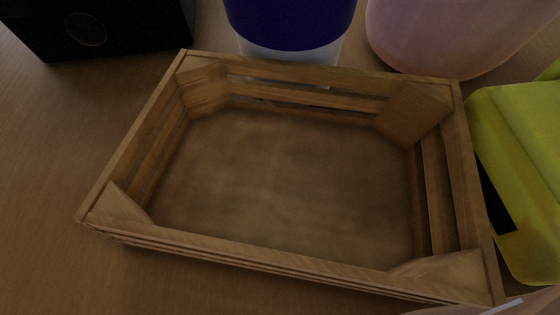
> Going by depth from the camera, is the wooden crate at pixel 213,198 the nearer one relative to point 5,21?
yep
> Hey, which is nearer the camera, point 16,193 or point 64,109?
point 16,193
> Along the viewing direction, how far away is point 36,111?
approximately 20.2 cm
> Depth estimate for point 112,153, please.
approximately 18.2 cm
> Checking: how far is point 64,109 from the wooden crate at pixel 213,198?
approximately 15.0 cm
> In this picture, how far from the camera is point 1,202?
approximately 16.7 cm
